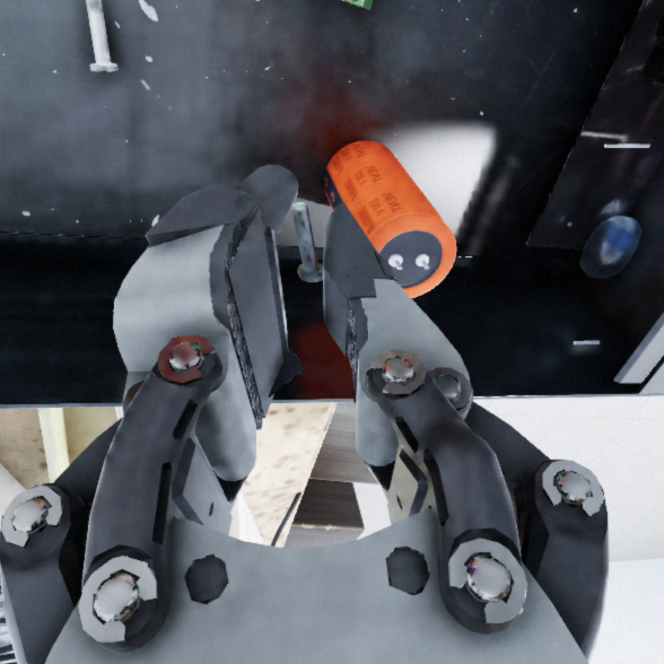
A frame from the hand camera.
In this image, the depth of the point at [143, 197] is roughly 217 millimetres.
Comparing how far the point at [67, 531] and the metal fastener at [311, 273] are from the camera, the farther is the metal fastener at [311, 273].
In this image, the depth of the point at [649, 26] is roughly 206 millimetres.
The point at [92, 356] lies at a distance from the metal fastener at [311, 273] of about 106 millimetres.
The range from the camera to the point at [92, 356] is 189 millimetres.
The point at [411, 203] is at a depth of 176 millimetres.
